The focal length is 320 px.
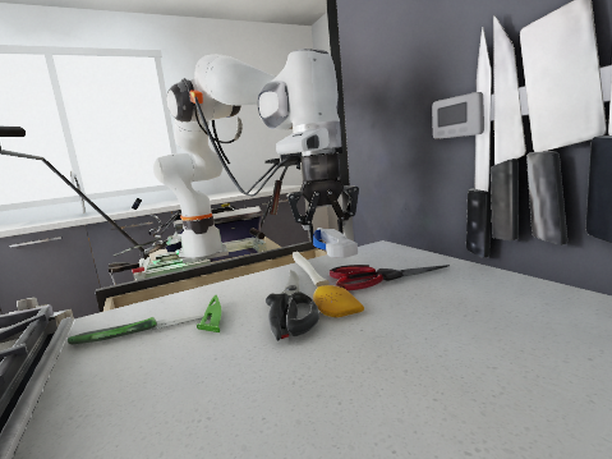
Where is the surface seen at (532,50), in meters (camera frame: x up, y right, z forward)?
(0.241, 0.302, 0.451)

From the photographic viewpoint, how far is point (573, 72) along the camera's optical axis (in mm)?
418

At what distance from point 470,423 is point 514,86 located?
451mm

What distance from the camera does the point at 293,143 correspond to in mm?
538

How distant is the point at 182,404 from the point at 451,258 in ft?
1.739

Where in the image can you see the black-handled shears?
(283, 316)

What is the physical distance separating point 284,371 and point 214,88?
2.239 feet

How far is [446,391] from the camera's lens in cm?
29.3

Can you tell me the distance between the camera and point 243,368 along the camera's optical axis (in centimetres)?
34.7

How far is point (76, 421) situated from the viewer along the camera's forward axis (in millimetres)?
287

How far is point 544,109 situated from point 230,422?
1.760 ft

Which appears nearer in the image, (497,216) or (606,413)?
(606,413)

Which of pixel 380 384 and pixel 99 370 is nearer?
pixel 380 384

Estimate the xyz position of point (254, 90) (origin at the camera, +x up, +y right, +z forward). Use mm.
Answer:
(339, -128, 770)

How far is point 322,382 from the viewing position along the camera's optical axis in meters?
0.316

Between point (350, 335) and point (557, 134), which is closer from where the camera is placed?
point (350, 335)

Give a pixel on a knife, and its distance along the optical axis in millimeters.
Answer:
(573, 99), 423 millimeters

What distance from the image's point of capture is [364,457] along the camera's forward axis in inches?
9.27

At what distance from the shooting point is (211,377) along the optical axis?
335mm
